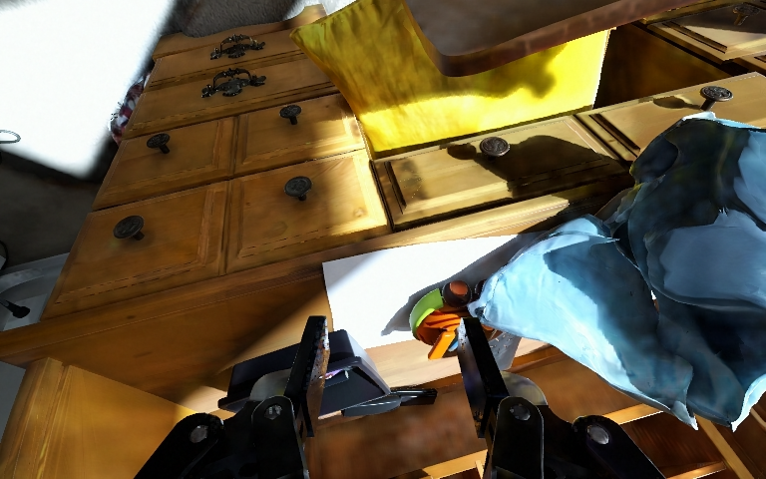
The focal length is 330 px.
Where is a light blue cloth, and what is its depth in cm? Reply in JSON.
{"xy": [599, 313], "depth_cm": 31.3}
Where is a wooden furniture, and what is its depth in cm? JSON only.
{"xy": [188, 107], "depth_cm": 54.5}
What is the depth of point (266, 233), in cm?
35.6
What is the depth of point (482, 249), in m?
0.33
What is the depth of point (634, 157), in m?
0.37
